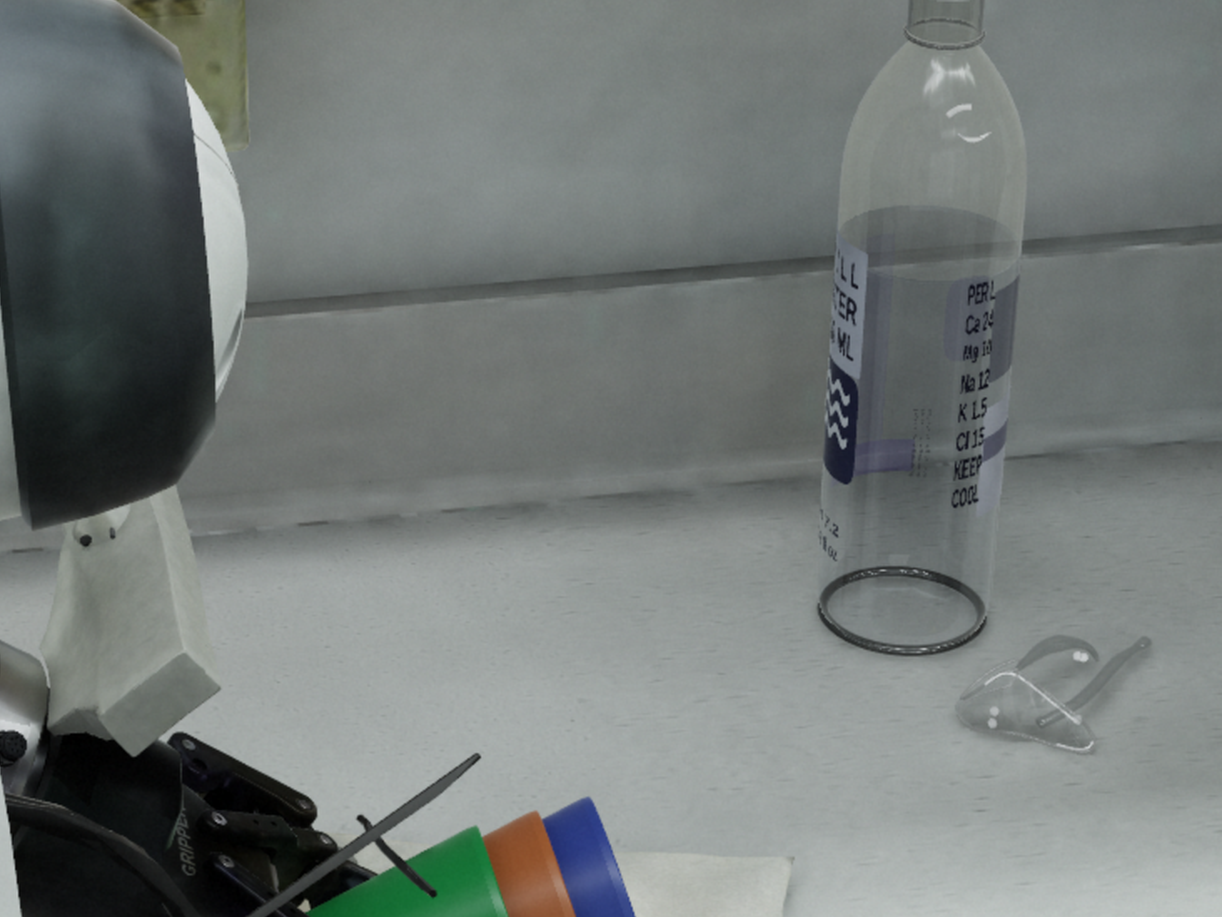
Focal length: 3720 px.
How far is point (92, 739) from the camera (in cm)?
118.9
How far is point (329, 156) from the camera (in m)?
1.653
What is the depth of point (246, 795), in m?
1.290
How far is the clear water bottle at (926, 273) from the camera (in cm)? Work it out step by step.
Real span ≈ 27.1 cm
Opposite edges: (898, 656), (943, 43)
Apparent span = √((943 − 898)² + (656 − 43)²) = 615 px
Distance from the camera = focal length × real span / apparent span = 3720 × 27.1 / 615 = 163.9 cm
